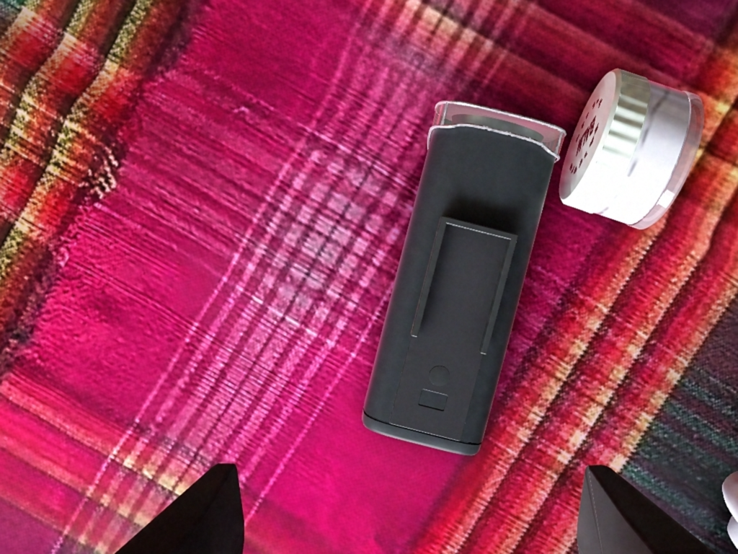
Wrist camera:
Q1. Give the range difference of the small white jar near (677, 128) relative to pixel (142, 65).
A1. -3cm

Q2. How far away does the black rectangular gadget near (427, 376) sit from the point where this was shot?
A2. 14cm

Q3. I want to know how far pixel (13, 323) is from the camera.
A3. 17cm

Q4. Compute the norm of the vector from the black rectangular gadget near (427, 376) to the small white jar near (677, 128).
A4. 7cm

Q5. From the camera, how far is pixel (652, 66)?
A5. 16cm

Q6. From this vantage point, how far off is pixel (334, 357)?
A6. 17cm

